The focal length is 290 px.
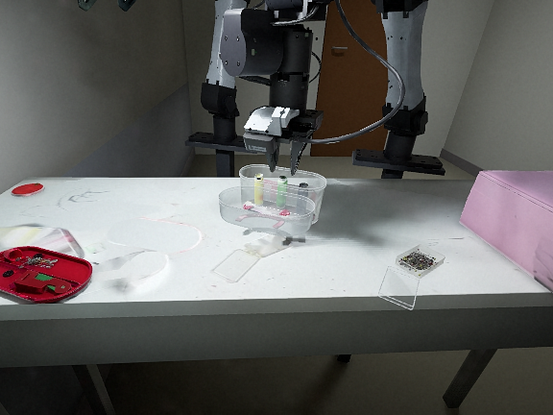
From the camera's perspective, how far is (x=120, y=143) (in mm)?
1152

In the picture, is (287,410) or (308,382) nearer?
(287,410)

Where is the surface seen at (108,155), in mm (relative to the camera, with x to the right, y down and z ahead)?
(-624, -194, 1039)

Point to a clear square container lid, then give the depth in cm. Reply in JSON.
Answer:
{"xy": [394, 291], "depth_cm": 36.7}

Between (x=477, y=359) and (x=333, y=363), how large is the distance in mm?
462

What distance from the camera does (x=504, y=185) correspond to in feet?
1.452

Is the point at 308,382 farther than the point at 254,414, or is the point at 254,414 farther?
the point at 308,382

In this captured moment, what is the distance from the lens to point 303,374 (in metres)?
1.079

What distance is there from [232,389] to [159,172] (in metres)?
1.245

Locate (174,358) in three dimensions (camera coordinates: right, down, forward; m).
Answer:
(-0.147, 0.214, 0.407)

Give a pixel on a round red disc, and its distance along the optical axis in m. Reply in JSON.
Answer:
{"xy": [36, 187], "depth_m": 0.535}

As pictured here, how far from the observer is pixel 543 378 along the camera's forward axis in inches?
45.14

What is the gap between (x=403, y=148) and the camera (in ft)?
2.344

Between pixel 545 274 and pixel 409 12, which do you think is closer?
pixel 545 274

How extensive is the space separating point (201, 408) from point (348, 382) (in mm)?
520

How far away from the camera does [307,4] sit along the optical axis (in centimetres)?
34.9

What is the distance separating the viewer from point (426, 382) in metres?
1.093

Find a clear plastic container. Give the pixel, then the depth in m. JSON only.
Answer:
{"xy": [266, 216], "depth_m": 0.391}

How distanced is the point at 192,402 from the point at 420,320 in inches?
34.46

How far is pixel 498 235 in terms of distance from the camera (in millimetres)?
455
